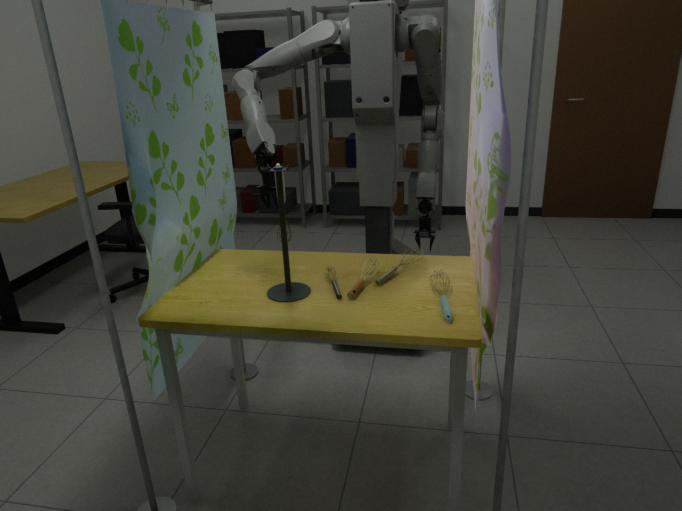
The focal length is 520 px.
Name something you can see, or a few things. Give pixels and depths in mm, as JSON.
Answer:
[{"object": "dark grey utensil rack", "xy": [275, 291], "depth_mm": 1682}, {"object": "blue handled whisk", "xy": [448, 311], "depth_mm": 1476}]

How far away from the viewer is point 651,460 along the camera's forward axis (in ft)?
6.308

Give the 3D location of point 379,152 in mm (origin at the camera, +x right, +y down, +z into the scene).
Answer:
(178, -475, 2387)

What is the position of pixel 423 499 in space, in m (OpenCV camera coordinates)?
(0.286, 0.850, 1.801)

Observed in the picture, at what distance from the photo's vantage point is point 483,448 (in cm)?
201.8

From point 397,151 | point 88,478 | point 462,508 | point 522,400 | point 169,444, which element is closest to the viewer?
point 462,508

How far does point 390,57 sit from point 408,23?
172 millimetres

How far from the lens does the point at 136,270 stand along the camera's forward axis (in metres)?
3.645

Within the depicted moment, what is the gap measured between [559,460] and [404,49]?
178.0cm

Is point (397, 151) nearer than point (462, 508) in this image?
No

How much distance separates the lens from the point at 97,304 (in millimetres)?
3363

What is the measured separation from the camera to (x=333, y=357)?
2.665 metres

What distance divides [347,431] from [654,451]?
1.178 m

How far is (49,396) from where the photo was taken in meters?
2.451

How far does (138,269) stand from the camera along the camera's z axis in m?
3.633

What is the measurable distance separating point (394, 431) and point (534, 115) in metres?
1.471

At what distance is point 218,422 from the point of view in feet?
7.310

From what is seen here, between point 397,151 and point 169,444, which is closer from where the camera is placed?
point 169,444
